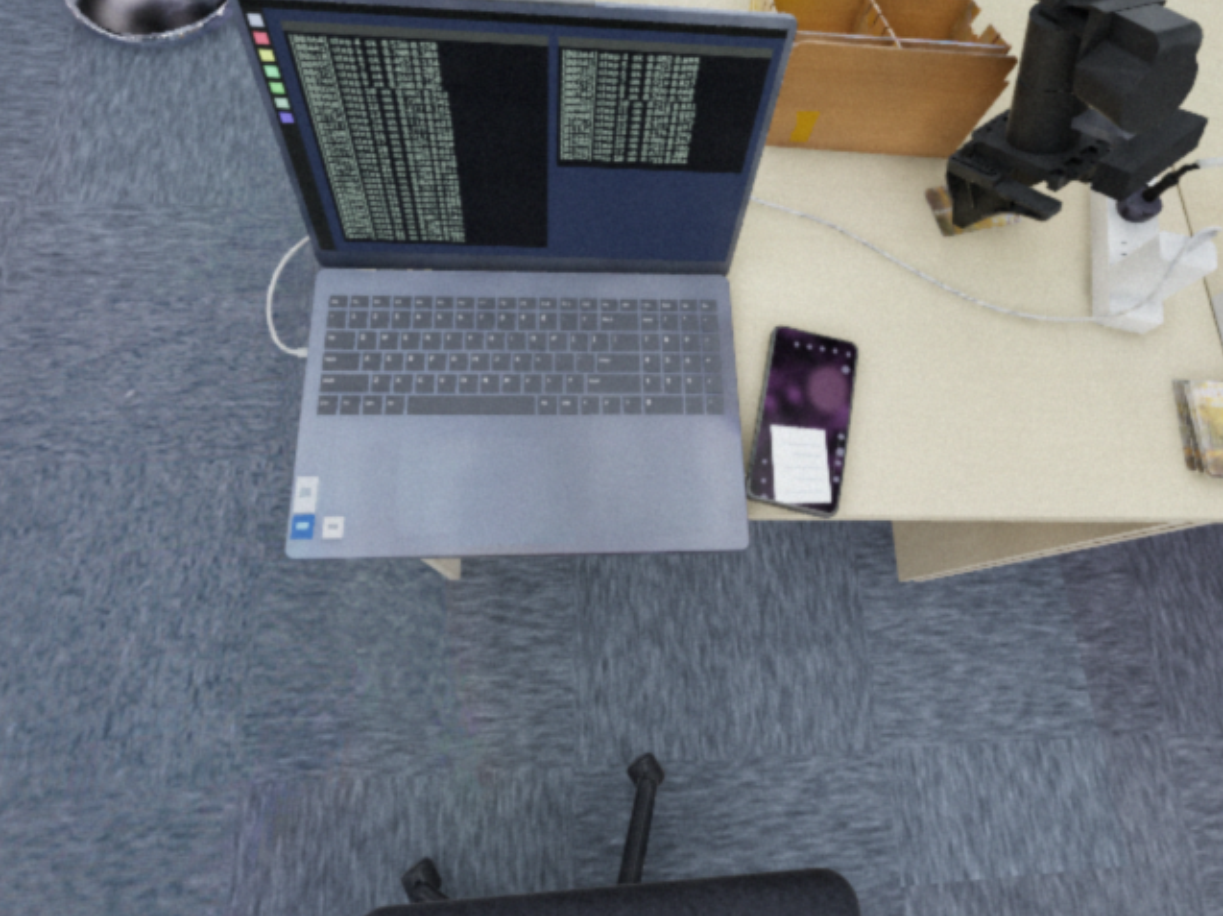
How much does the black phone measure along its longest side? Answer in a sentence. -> My estimate is 15.8 cm.
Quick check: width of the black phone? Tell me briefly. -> About 8.0 cm across.
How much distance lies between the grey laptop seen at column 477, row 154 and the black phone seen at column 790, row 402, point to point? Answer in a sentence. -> I get 32.0 cm.
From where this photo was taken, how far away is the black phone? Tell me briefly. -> Estimated at 65.8 cm.
